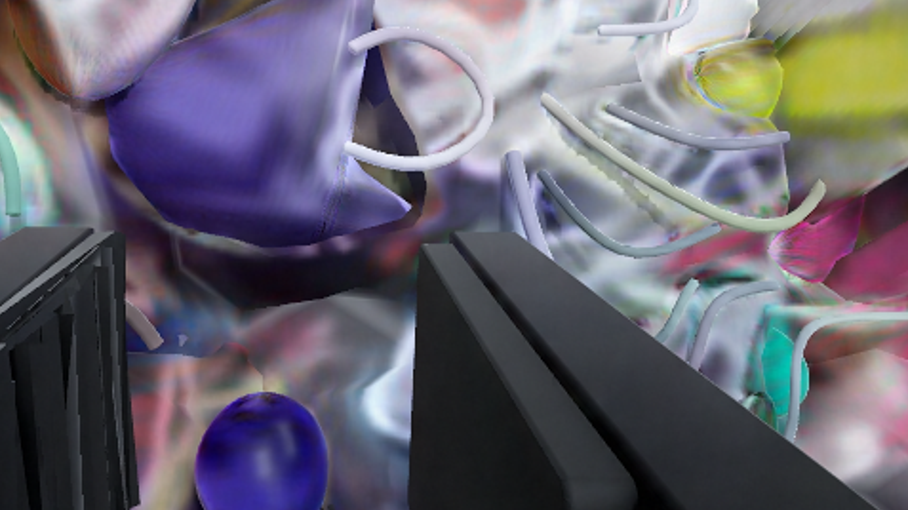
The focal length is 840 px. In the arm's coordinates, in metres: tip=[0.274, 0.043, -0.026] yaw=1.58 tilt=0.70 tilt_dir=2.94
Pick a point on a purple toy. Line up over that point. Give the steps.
Purple toy: pixel (282, 172)
Spot straight below the gripper: (237, 447)
Offset right in the image: about 0.005 m
Offset up in the image: about 0.040 m
Image right, in the arm's axes = (cos(yaw), sin(yaw)) = (cos(1.58), sin(1.58)) = (-0.009, 1.000)
Image up, in the arm's axes = (-sin(yaw), cos(yaw)) = (-1.000, -0.009)
Move = offset right * image right + offset up * image up = 0.005 * (-0.009, 1.000) + 0.040 * (-1.000, -0.009) = (-0.040, 0.005) m
Target = tip + move = (0.274, 0.043) + (-0.040, 0.005) = (0.234, 0.048) m
Distance to move = sqrt((-0.040)^2 + 0.005^2) = 0.040 m
Lined up already (within 0.02 m)? 0.040 >= 0.02, so no
